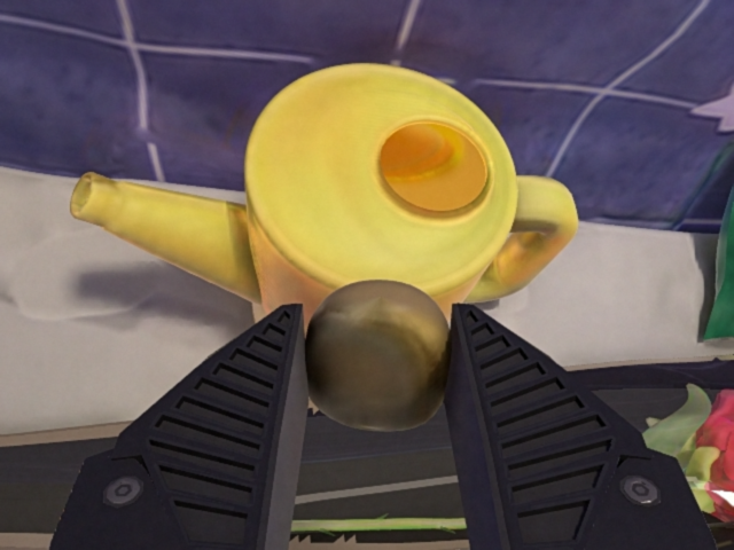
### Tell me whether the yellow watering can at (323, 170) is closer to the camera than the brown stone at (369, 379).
No

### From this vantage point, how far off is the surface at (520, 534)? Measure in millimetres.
The camera is 87 millimetres from the surface at (520, 534).

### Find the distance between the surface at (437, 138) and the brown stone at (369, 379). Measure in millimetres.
roughly 164 millimetres

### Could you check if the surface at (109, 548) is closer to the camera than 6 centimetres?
No

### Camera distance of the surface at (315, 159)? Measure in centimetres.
Around 22 centimetres.

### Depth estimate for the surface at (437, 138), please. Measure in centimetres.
The depth is 27 centimetres.

